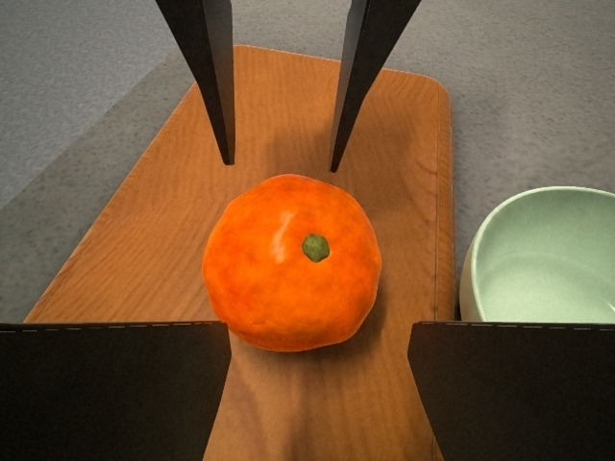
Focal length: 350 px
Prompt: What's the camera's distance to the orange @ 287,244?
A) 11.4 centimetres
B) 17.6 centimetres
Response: A

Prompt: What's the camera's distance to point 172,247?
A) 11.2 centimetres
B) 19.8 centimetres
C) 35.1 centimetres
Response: B

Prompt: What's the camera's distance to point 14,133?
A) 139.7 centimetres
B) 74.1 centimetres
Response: A

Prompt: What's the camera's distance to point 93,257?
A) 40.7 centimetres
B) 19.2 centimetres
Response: B

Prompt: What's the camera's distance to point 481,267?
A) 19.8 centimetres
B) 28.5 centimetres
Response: A

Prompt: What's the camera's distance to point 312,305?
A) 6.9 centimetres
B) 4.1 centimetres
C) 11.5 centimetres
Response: C

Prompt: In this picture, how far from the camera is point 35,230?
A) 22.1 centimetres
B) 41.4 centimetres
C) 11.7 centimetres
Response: A

